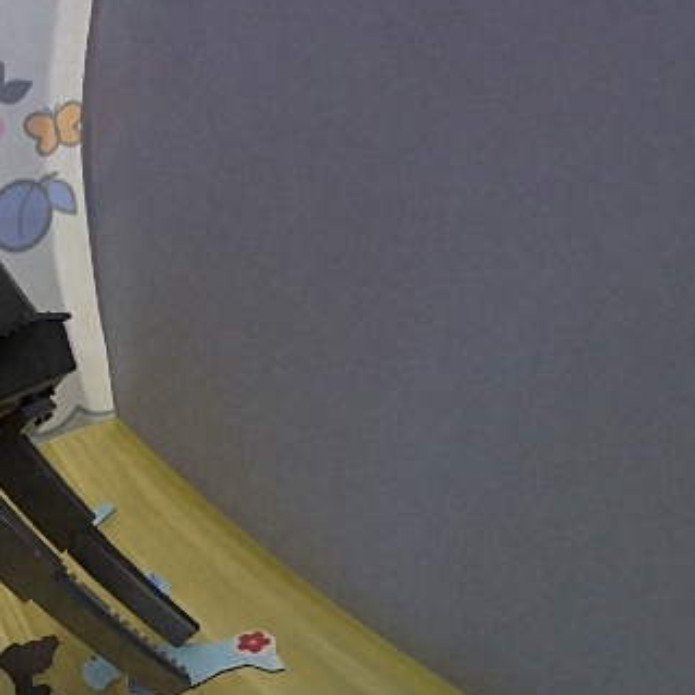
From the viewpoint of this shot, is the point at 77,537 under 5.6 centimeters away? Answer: No.
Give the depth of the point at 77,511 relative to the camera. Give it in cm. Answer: 13.9 centimeters.
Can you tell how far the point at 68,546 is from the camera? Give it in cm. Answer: 13.9 centimeters.
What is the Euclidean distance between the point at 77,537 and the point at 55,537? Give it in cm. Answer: 0.9 centimeters.
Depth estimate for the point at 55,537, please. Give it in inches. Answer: 5.4 inches.
